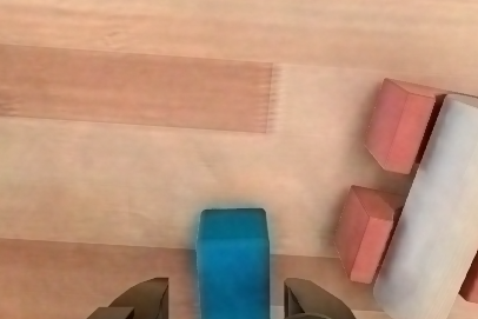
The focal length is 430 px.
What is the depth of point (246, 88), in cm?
17.8
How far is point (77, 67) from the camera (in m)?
0.175
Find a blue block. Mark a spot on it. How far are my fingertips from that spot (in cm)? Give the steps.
Where the fingertips would meet: pixel (228, 311), depth ≈ 16.5 cm
Blue block: pixel (243, 293), depth ≈ 17.5 cm
Ahead = object depth − fingertip depth = 17.5 − 16.5 = 1.0 cm
Right of the fingertips ≈ 0.6 cm
Down from the fingertips ≈ -0.3 cm
Distance = √(ahead² + right² + down²) = √(1.0² + 0.6² + (-0.3)²) = 1.2 cm
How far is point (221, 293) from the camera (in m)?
0.175
